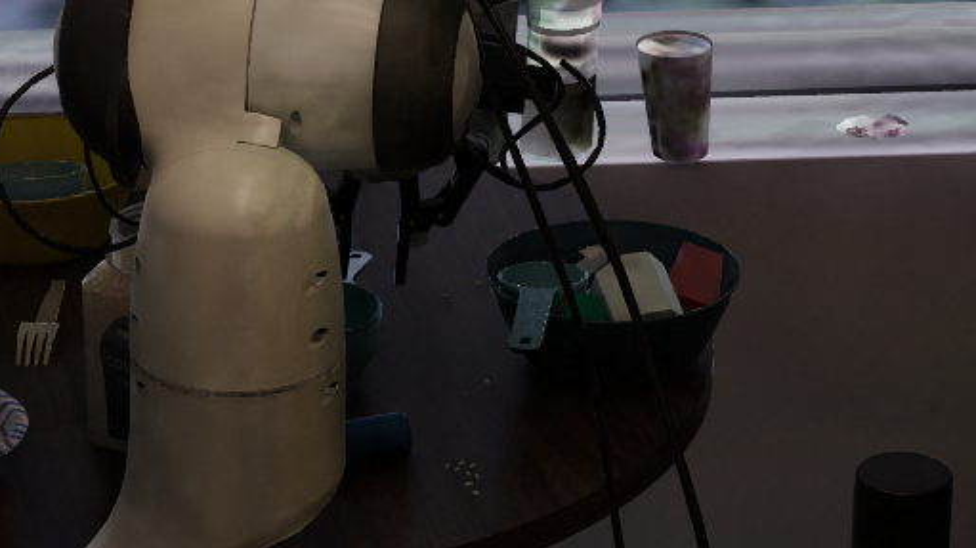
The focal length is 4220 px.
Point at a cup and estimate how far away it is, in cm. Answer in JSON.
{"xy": [667, 67], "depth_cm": 368.3}
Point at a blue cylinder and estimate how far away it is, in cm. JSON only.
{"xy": [367, 449], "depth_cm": 275.4}
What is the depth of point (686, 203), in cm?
375.4
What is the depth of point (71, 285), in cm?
303.5
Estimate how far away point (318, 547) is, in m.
2.667
